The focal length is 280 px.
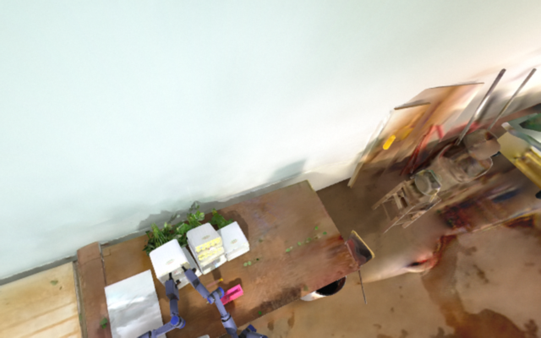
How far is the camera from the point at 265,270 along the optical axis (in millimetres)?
2224

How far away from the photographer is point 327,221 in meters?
2.509

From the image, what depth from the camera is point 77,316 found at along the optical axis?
192.0 cm

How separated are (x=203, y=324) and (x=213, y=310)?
0.347ft

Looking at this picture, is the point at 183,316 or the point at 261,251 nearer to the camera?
the point at 183,316

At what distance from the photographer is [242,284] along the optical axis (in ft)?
7.058

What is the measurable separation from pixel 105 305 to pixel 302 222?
1.601 metres

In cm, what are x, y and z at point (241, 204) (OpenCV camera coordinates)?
(-25.9, 32.0, 250.4)

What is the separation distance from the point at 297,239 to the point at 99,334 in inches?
60.97

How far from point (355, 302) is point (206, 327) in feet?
5.335

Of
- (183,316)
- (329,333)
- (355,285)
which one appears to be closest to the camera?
(183,316)

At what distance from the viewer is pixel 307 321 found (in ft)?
9.025

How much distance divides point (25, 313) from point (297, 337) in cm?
214.7

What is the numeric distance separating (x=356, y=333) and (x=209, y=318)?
5.135 ft

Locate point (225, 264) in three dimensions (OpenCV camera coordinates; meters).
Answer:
(-0.356, 0.749, 2.217)

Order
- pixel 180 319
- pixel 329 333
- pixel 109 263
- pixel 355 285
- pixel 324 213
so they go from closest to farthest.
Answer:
pixel 180 319, pixel 109 263, pixel 324 213, pixel 329 333, pixel 355 285

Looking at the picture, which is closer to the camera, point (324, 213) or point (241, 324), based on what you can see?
point (241, 324)

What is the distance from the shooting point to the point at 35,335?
1.837 meters

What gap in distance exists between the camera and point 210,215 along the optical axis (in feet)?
7.925

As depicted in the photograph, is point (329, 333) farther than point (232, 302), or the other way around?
point (329, 333)

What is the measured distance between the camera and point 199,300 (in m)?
2.059

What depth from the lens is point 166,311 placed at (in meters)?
1.998

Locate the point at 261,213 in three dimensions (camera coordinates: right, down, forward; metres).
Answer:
(-0.078, 0.391, 2.482)
